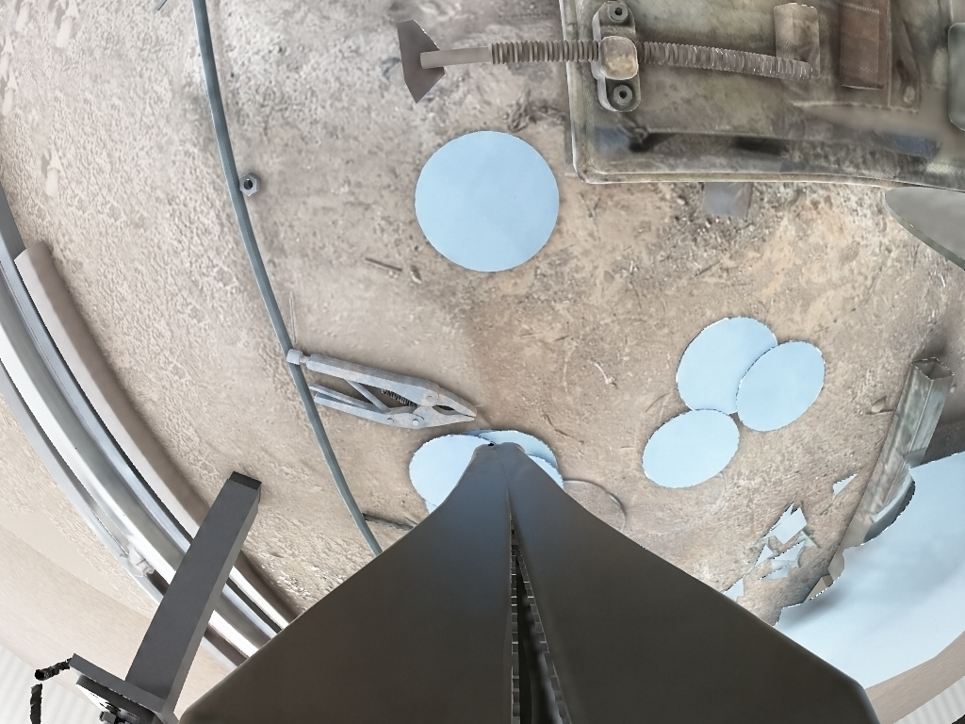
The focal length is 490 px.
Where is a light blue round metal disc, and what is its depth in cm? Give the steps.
Pixel: (500, 205)
Endpoints: (424, 233), (551, 169)
Size in the image = √((551 − 424)² + (233 − 169)²) = 142 px
Actual size ≈ 11.6 cm
Depth = focal length × actual size / size in the image = 490 × 11.6 / 142 = 40.0 cm
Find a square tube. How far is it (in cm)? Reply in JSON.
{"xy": [903, 453], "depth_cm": 45.7}
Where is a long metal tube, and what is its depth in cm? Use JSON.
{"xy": [147, 451], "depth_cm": 50.7}
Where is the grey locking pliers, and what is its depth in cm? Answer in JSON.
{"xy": [427, 393], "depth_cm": 45.7}
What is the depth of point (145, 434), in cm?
51.1
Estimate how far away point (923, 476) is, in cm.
43.1
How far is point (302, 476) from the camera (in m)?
0.543
